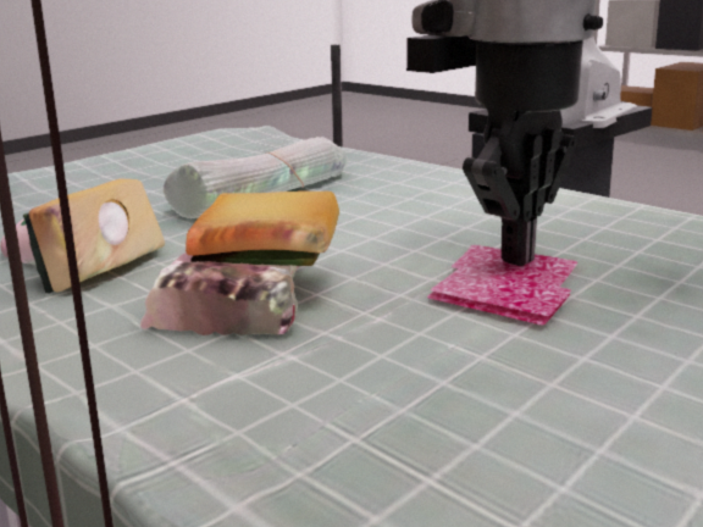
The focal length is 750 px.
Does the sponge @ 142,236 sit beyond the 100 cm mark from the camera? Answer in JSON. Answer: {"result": false}
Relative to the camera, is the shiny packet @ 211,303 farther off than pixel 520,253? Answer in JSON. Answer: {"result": false}
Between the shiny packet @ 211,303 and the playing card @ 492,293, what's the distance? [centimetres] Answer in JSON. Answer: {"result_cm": 19.6}
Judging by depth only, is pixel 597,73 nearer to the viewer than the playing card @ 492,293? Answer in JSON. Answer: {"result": false}
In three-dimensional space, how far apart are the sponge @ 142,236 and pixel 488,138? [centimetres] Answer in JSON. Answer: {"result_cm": 29.0}
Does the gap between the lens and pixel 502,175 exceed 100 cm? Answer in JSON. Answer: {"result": false}
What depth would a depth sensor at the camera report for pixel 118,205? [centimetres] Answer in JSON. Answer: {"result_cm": 59.5}
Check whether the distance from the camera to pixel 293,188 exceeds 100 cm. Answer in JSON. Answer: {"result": false}
